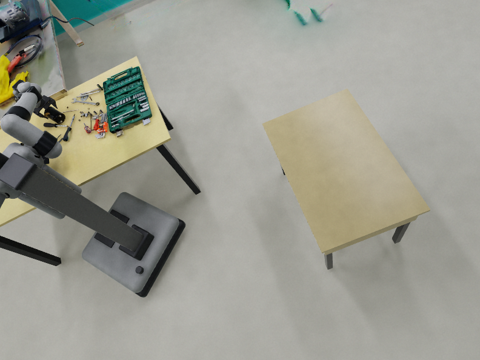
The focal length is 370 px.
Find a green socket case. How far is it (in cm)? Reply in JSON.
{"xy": [132, 82], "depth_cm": 212.3}
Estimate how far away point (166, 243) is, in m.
2.18
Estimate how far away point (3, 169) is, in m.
1.36
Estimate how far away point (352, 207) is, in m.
1.61
